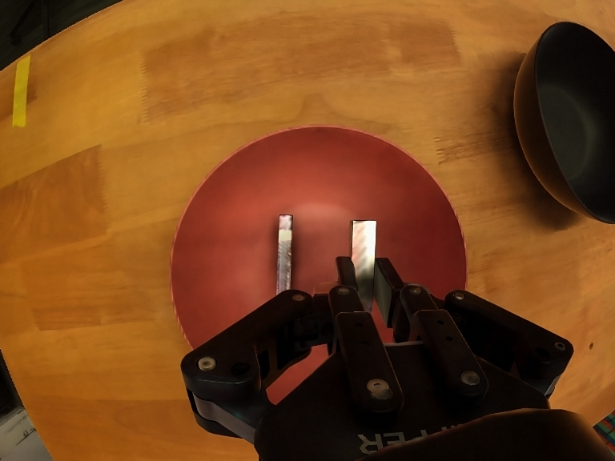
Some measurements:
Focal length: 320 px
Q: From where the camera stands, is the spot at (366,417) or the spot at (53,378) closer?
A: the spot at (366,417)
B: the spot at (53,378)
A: A: the spot at (366,417)
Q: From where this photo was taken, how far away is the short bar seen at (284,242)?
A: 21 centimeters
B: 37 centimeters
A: A: 21 centimeters
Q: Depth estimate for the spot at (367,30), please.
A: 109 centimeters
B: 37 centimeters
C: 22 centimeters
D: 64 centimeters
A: C: 22 centimeters
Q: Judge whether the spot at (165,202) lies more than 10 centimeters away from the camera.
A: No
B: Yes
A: B: Yes
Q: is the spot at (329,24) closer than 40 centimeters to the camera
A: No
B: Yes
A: B: Yes
